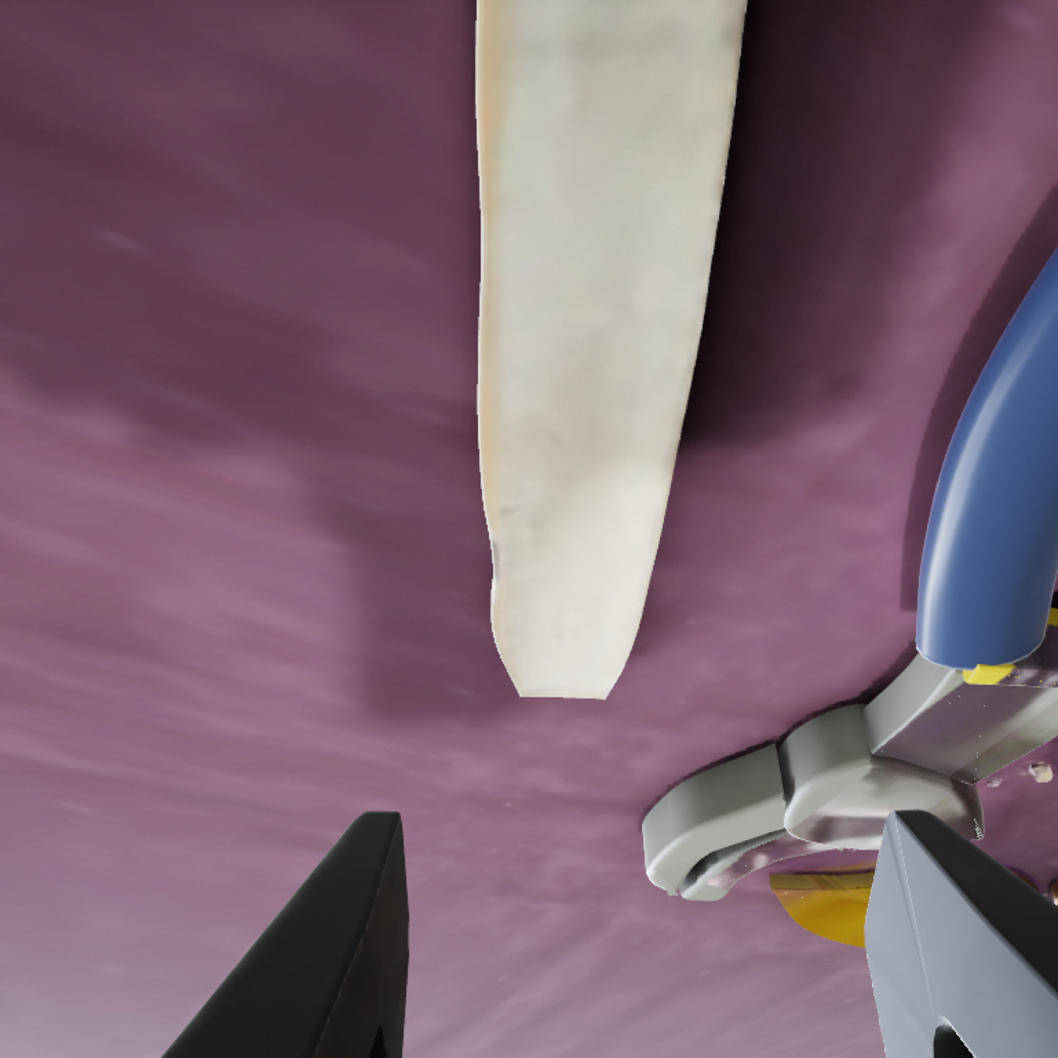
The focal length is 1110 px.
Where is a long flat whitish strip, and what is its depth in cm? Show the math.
Position in the image: (587, 273)
Edge pixels: (478, 349), (698, 349)
Span in the image = 698 - 478 = 220 px
True span ≈ 2.6 cm
Depth = focal length × true span / span in the image = 1110 × 2.6 / 220 = 13.1 cm
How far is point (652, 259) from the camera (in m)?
0.124
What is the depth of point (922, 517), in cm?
16.5
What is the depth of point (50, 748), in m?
0.212
